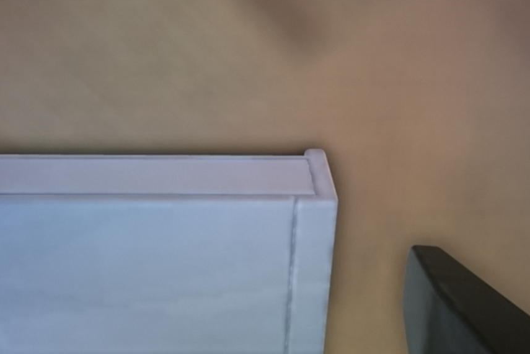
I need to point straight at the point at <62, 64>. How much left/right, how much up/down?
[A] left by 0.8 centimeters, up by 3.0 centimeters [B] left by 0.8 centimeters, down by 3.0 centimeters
[A] left by 0.8 centimeters, up by 3.0 centimeters
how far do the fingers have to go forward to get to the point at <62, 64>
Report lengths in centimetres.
1.0 centimeters
